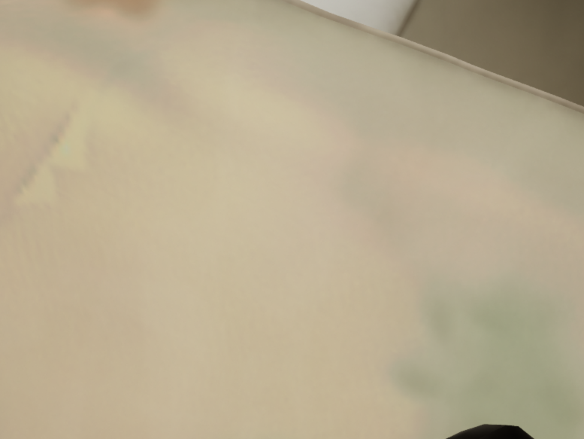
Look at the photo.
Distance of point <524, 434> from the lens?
roughly 5.3 cm

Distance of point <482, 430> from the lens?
roughly 5.5 cm

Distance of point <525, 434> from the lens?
roughly 5.4 cm

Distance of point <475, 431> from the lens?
roughly 5.5 cm

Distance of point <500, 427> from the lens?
roughly 5.4 cm

